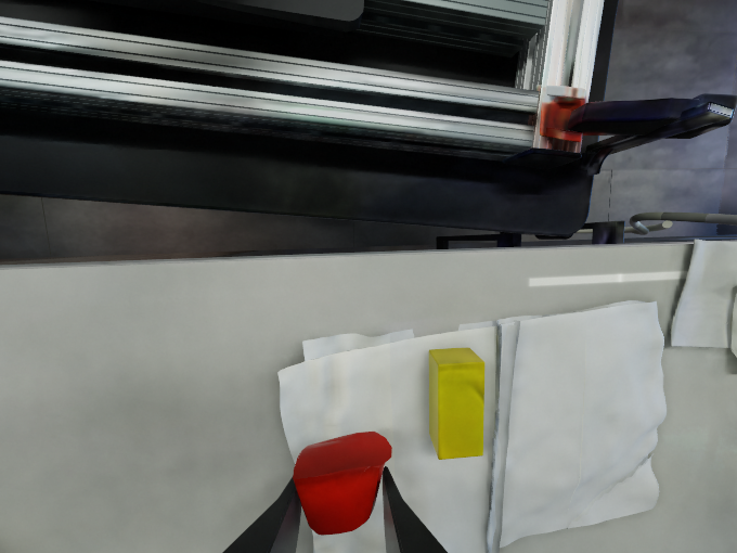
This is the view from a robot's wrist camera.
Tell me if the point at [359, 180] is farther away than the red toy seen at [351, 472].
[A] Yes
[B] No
[A] Yes
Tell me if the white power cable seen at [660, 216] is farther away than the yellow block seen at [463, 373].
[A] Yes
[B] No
[A] Yes
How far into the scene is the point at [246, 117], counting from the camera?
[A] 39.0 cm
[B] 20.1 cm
[B] 20.1 cm
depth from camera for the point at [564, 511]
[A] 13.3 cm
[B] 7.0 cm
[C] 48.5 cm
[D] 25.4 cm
[D] 25.4 cm
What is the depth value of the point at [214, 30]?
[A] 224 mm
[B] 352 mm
[A] 224 mm
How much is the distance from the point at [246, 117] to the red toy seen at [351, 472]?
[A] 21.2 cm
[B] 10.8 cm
[A] 21.2 cm
